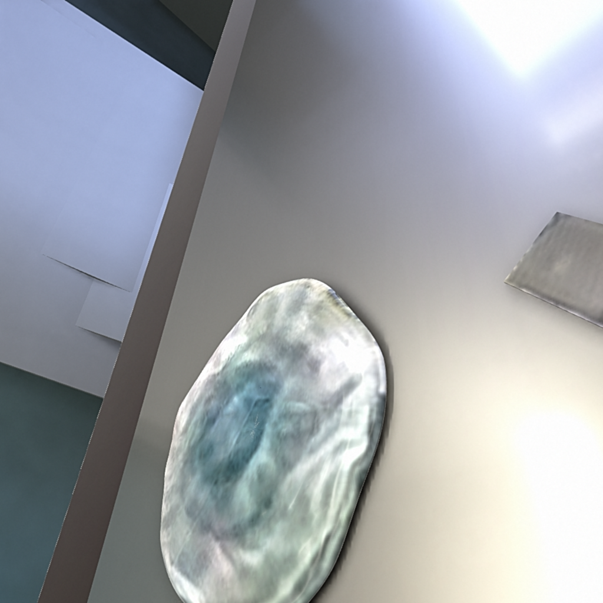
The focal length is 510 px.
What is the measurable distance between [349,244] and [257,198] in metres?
0.16

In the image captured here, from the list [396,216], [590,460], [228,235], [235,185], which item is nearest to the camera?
[590,460]

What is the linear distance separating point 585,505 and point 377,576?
0.08 metres

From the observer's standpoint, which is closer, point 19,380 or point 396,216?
point 396,216

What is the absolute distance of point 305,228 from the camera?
353 millimetres

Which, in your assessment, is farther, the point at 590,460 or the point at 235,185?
the point at 235,185

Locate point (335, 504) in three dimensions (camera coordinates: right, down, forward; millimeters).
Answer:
(14, 82, 207)

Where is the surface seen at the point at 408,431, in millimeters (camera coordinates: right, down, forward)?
(44, 53, 209)

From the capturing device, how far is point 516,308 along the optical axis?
199 mm

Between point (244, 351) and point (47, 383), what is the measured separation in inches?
46.22

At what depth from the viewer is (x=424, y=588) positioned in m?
0.17

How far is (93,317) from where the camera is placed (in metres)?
1.29

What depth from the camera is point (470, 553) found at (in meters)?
0.17

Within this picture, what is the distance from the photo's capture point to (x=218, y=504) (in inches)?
10.26

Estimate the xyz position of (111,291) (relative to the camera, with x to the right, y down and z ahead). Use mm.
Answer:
(-501, -27, 1348)

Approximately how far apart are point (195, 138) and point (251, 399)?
52.1 centimetres

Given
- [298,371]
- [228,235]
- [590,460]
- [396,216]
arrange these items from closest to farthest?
[590,460]
[298,371]
[396,216]
[228,235]

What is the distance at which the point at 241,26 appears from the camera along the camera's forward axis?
84.9 centimetres

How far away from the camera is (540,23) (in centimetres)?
27.3

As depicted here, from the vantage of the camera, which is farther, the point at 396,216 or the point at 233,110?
the point at 233,110

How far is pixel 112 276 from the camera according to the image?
53.81 inches

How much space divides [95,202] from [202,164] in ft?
3.12

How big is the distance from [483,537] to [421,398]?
0.192 ft
